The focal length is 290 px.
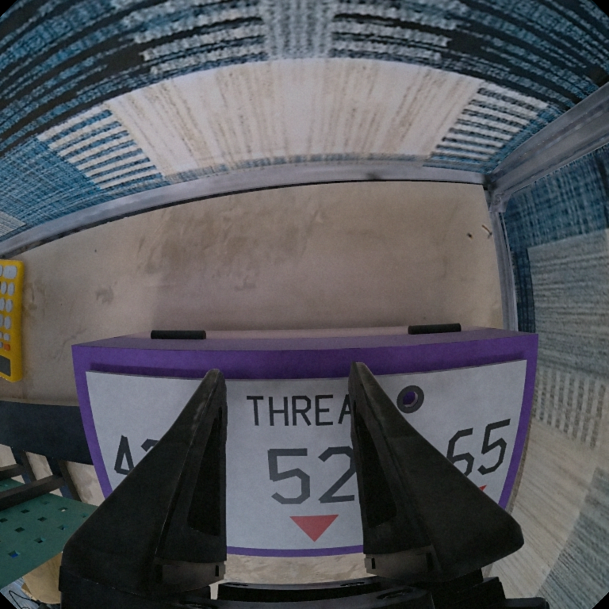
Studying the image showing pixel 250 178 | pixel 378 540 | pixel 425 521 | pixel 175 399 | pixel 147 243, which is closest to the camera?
pixel 425 521

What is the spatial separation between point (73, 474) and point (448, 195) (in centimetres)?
50.3

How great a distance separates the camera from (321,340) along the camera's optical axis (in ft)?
0.505

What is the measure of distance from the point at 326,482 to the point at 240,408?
0.056 metres

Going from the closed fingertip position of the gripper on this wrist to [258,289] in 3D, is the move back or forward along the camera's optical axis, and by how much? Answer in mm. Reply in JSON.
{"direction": "forward", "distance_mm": 122}

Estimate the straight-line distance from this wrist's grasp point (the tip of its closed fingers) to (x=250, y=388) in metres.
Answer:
0.026

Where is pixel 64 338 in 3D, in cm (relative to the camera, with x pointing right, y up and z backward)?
(-24.3, -3.4, -22.0)

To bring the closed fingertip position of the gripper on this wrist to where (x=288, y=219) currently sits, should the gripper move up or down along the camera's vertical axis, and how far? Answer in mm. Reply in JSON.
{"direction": "up", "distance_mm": 96}

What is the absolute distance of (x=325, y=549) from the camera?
0.125m

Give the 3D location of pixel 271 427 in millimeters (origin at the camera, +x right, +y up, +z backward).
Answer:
(-15, -55, -120)

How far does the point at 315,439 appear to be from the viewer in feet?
0.396

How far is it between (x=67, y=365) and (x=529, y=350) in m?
0.382

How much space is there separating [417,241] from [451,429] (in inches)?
6.24

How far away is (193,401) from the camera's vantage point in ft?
0.260

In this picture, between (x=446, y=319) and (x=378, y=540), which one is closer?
(x=378, y=540)

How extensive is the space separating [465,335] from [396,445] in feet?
0.372

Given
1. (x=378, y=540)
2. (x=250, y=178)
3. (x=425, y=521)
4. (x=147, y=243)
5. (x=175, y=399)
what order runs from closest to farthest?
(x=425, y=521), (x=378, y=540), (x=175, y=399), (x=147, y=243), (x=250, y=178)

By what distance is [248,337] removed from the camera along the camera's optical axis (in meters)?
0.174

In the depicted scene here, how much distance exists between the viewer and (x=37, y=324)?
21.9 centimetres

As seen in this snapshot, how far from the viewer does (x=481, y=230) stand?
0.756ft

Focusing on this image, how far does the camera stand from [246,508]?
0.394ft

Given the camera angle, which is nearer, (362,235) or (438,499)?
(438,499)

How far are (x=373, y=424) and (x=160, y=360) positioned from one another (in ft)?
0.330

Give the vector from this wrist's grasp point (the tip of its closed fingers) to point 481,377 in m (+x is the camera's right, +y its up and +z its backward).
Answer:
(0.095, -0.008, -0.020)

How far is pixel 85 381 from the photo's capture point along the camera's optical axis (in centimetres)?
12.2

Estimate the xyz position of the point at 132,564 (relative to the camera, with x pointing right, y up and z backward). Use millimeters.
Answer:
(-30, -46, -30)

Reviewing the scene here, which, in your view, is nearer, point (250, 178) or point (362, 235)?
point (362, 235)
